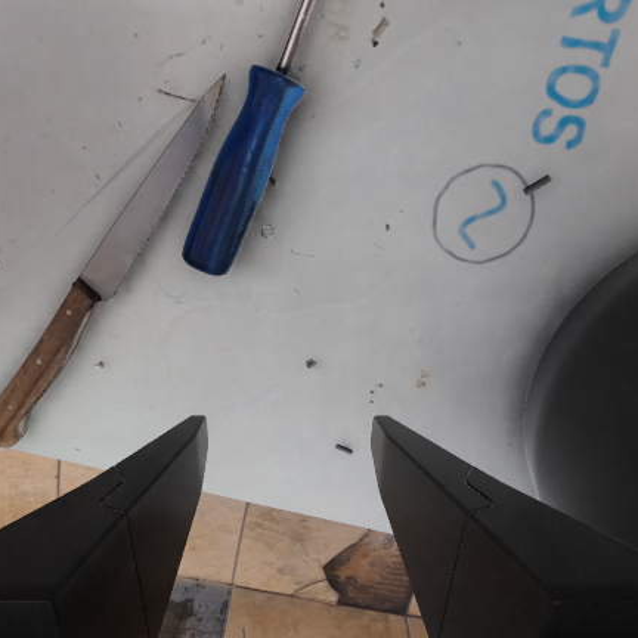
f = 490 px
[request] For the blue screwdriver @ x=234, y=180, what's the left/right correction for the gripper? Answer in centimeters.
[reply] 2.1cm left
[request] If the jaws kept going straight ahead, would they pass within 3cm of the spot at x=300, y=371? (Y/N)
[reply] N
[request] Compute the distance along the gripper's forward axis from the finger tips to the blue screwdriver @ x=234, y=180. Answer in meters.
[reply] 0.091m
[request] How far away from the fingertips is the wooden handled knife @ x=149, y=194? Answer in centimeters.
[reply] 13.2cm
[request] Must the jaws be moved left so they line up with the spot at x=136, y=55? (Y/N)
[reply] Y
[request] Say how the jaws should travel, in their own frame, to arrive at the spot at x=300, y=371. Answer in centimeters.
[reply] 0.8cm right, 4.6cm down and 10.2cm forward
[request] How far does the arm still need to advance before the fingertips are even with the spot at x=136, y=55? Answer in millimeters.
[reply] 122mm
